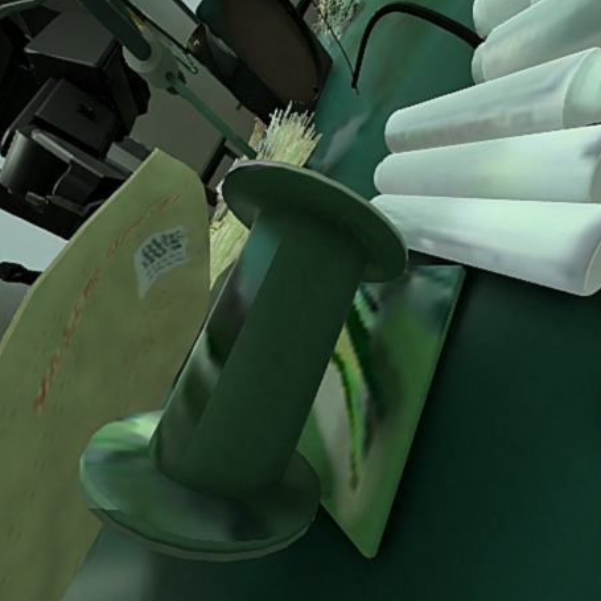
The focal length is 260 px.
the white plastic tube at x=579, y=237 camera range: 41 mm
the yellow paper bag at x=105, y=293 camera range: 160 mm
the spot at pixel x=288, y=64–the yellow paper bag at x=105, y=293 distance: 304 mm
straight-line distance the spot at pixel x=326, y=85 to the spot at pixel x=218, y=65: 116 mm
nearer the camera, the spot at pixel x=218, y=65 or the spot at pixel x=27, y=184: The spot at pixel x=218, y=65
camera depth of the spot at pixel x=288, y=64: 299 mm
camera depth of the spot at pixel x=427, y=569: 54 mm
